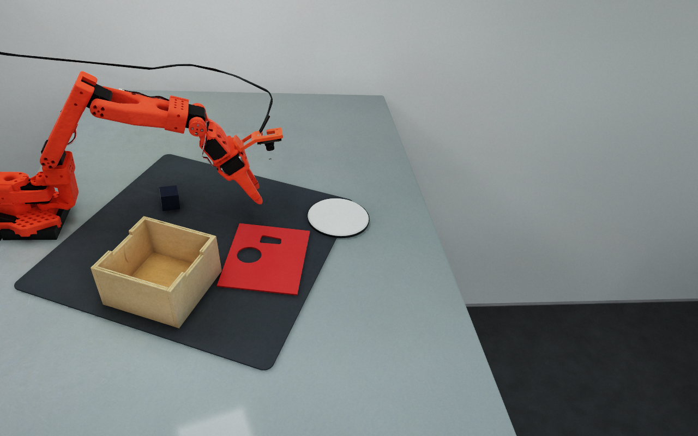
From the look of it, the wooden box is 87.6 cm from the camera.
The real-world width of the wooden box is close to 14.9 cm.
